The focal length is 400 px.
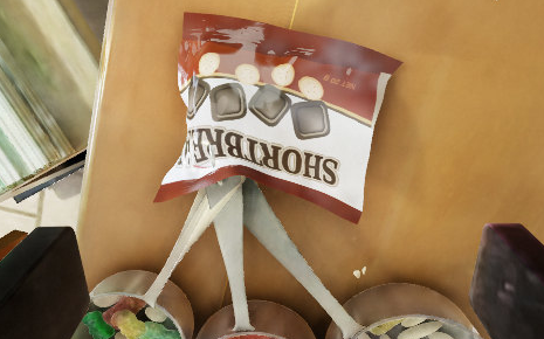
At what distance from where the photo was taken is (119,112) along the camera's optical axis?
0.650 feet

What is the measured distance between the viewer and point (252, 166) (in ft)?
0.540

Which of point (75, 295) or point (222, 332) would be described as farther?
point (222, 332)

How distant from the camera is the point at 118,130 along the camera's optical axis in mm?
200

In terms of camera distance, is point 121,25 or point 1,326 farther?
point 121,25

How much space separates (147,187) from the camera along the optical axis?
207mm

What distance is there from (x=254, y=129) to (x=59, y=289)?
0.099m

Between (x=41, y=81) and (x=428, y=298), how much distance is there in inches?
11.64

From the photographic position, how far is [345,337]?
0.181m

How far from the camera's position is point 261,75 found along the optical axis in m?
0.174

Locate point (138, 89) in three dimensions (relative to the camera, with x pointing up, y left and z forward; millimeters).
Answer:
(39, 65, 195)

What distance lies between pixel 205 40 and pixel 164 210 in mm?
89

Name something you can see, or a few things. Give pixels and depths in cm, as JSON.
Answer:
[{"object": "green jelly sweet", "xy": [155, 333], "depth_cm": 21.6}, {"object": "snack wrapper", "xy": [270, 123], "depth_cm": 16.4}, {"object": "yellow jelly sweet", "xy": [122, 320], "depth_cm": 20.8}]

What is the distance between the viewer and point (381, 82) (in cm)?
18.7

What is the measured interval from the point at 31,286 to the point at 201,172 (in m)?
0.101

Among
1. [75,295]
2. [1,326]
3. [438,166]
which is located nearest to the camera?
[1,326]

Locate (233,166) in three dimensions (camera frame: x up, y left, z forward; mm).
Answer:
(1, 16, 162)

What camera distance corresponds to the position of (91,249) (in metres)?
0.216
